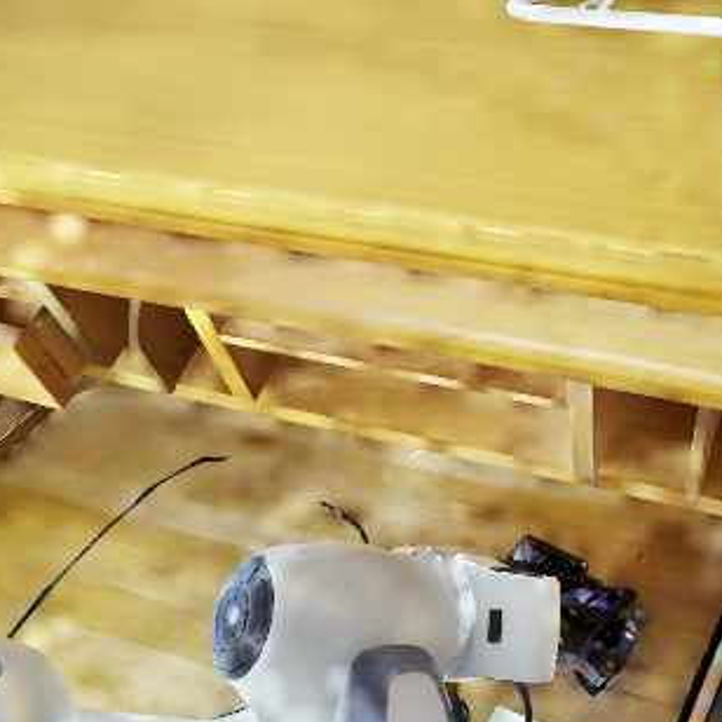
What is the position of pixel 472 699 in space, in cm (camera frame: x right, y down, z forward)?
(8.9, 27.1, 75.9)

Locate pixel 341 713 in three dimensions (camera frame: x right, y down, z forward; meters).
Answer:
(-0.010, 0.191, 0.518)

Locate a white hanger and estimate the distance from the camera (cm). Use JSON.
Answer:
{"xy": [697, 26], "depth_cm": 45.6}

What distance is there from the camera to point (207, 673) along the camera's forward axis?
0.827 meters

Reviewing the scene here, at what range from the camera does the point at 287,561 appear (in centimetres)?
54.5

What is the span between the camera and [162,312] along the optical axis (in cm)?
78.9

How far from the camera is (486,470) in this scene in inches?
34.88

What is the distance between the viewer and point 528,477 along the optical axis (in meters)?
0.871

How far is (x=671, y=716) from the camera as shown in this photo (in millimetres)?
714

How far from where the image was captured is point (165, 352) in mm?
800

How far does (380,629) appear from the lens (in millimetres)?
549
